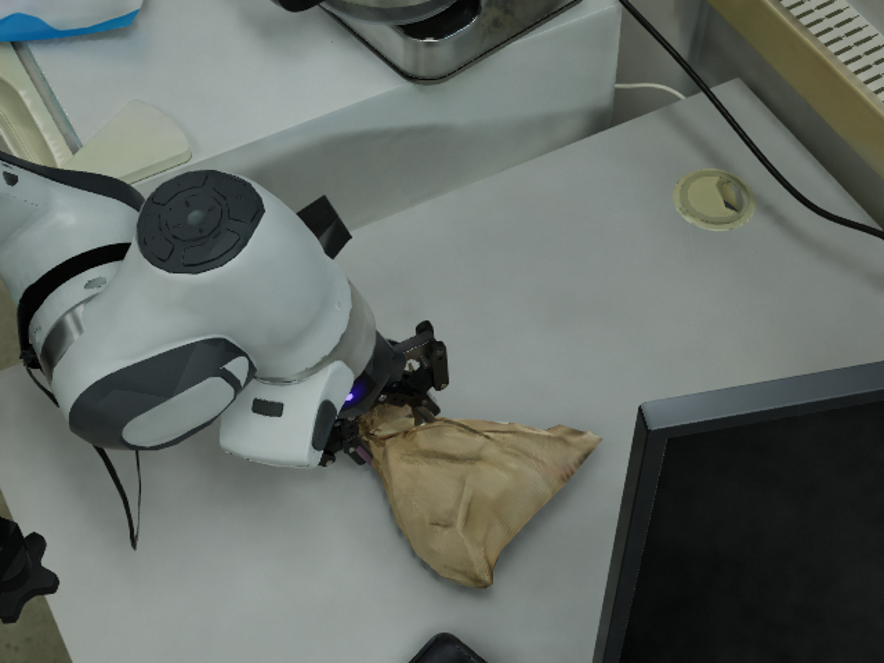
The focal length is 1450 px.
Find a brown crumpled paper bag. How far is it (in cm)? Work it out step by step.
Pixel: (455, 507)
Edges: (460, 584), (481, 420)
Apparent size = sqrt((481 - 460)^2 + (584 - 420)^2) = 165 px
Actual size: about 12.1 cm
Distance = focal length * actual size / apparent size = 1450 * 12.1 / 165 = 106.3 cm
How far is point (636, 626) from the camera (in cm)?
66.6
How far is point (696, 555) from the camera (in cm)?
62.2
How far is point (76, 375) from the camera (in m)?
0.82
